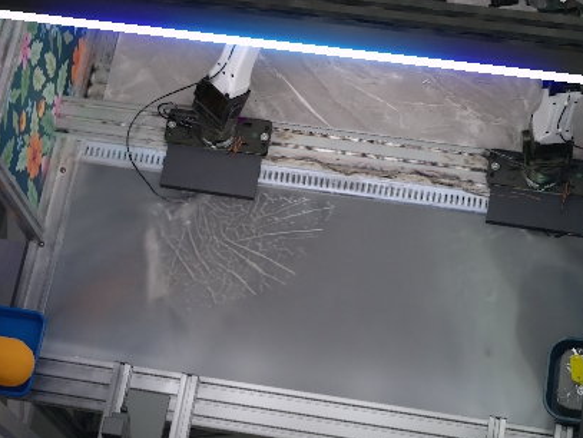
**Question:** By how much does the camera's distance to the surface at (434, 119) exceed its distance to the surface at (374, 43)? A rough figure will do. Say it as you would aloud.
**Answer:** ninety-nine centimetres

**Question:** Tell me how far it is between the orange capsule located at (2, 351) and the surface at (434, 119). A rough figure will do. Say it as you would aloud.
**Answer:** ninety-one centimetres

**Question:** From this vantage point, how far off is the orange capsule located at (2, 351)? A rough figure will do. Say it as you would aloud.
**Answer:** two hundred thirty-four centimetres

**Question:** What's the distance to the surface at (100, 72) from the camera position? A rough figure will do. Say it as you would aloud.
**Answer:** two hundred sixty-six centimetres

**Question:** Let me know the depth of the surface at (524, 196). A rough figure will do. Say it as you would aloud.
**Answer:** two hundred forty-seven centimetres

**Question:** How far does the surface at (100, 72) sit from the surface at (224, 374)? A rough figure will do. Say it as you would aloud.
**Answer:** sixty-seven centimetres

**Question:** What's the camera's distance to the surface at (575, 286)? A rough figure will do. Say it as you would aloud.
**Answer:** two hundred forty-two centimetres

